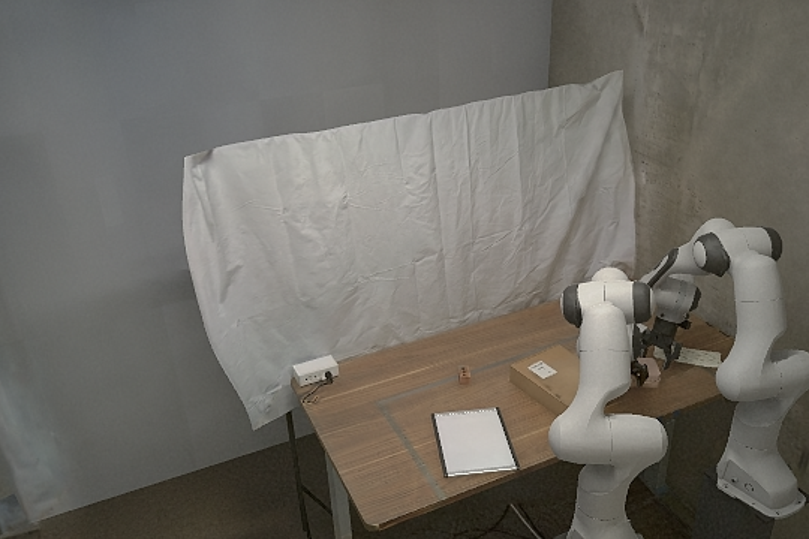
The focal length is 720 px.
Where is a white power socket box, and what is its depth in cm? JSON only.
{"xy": [313, 367], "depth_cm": 239.9}
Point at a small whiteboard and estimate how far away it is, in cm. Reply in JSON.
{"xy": [469, 452], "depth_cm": 205.6}
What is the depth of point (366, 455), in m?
2.073
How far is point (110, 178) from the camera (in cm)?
262.4
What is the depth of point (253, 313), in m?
2.268
